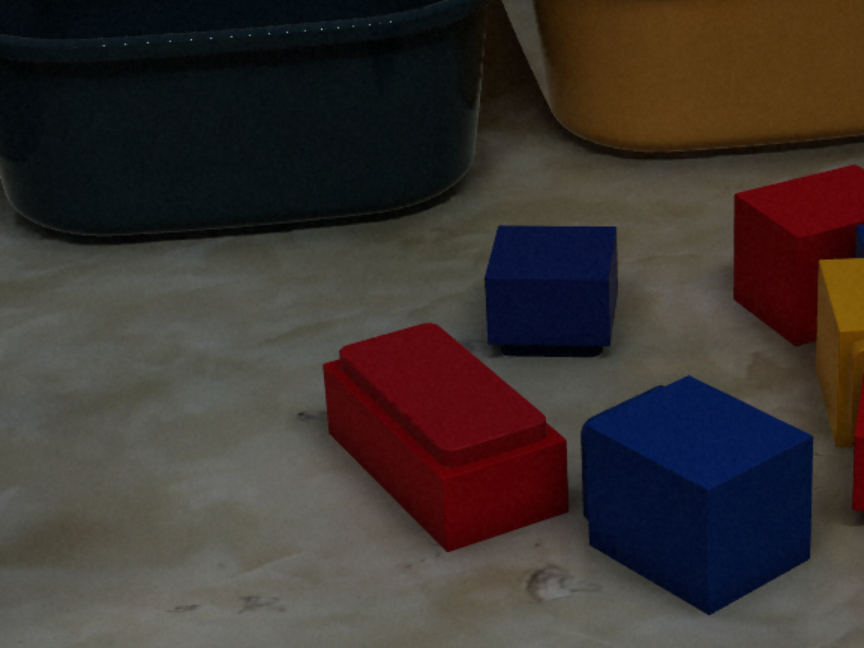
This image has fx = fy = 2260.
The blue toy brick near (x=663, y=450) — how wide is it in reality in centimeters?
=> About 5.6cm across.
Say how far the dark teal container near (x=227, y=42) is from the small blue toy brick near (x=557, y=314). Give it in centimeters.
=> About 12.2cm.
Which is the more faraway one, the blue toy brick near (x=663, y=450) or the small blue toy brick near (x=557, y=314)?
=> That would be the small blue toy brick.
